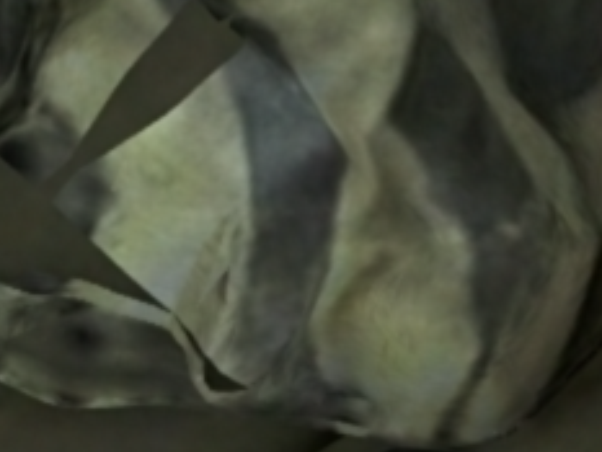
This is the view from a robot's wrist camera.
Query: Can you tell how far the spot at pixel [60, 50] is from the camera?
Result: About 0.319 meters from the camera.
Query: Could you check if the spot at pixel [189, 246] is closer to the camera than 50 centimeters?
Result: Yep.
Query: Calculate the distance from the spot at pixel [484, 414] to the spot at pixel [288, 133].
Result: Just about 0.088 meters.
